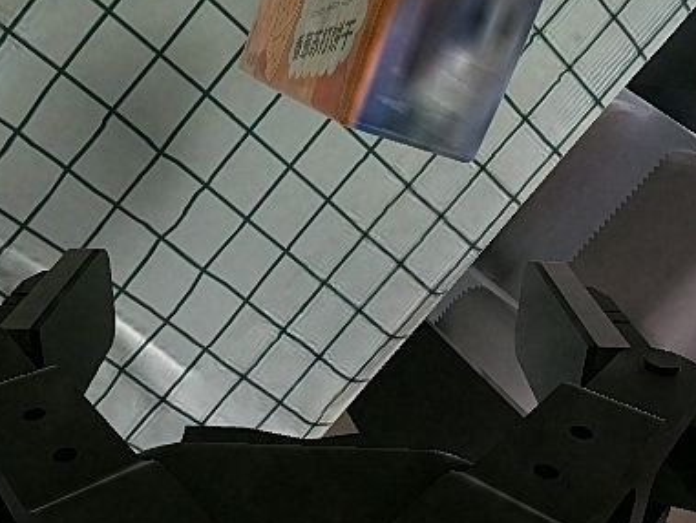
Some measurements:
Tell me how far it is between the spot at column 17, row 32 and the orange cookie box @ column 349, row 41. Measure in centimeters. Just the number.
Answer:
27.5
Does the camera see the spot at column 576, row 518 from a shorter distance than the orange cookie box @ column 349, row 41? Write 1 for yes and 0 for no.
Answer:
1
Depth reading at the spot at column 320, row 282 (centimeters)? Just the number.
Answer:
52.8
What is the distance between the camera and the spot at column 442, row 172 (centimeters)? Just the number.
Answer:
53.0
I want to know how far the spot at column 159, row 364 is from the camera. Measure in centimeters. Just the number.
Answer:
50.9
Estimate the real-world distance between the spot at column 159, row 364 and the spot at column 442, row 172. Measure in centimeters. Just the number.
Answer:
25.1
